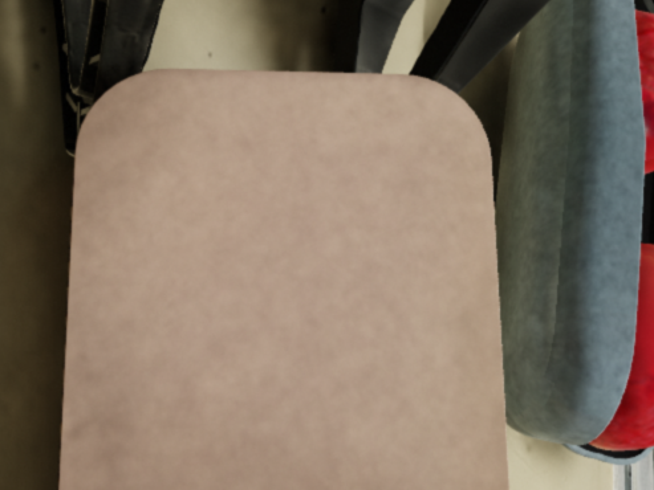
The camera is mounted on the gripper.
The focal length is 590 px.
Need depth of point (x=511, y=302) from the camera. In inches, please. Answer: About 6.8 in.
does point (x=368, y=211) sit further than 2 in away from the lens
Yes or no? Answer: Yes.
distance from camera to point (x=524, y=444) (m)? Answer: About 0.212 m.
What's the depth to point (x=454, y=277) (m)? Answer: About 0.095 m.
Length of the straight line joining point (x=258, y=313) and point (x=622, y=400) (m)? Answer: About 0.109 m.
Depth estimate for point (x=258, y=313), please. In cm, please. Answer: About 9.0 cm.
